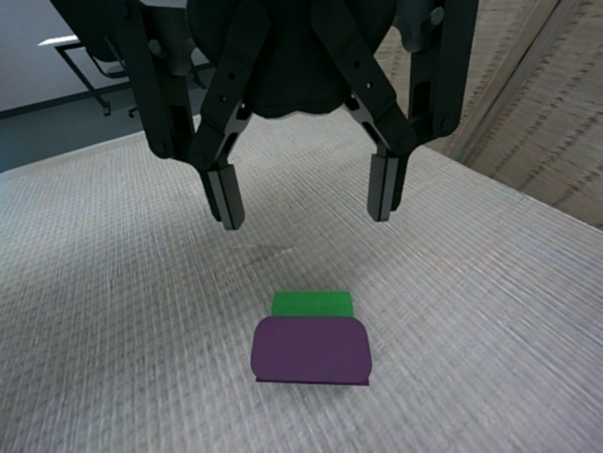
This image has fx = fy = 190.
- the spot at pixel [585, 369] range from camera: 140 mm.
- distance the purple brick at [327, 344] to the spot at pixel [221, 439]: 119 mm.
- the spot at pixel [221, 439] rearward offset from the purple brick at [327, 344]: 37 mm.
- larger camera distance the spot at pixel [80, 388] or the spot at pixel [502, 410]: The spot at pixel [80, 388].
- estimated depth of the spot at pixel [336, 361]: 92 mm.
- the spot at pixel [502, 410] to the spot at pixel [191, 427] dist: 220 mm.
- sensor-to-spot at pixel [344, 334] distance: 98 mm.
